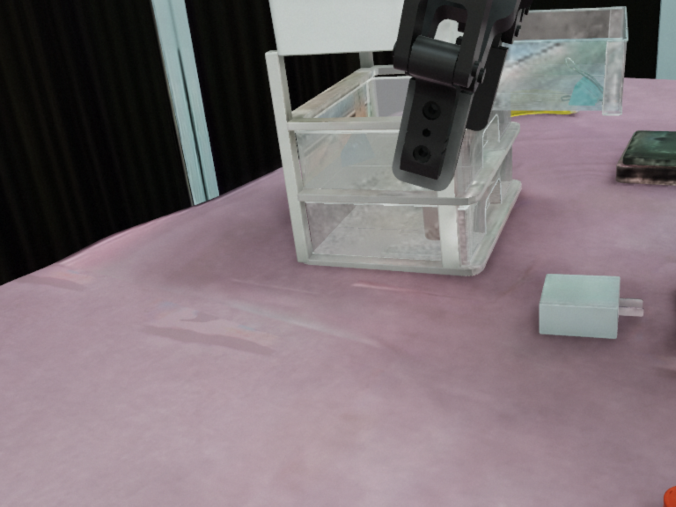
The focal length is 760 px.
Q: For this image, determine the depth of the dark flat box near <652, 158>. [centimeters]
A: 75.1
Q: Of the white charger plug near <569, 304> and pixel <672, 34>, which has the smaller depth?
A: white charger plug near <569, 304>
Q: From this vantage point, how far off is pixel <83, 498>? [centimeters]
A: 42.5
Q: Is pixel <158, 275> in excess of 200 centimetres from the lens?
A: No.
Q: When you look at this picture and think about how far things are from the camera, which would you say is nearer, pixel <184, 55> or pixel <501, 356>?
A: pixel <501, 356>
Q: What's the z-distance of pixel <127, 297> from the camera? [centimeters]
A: 65.2
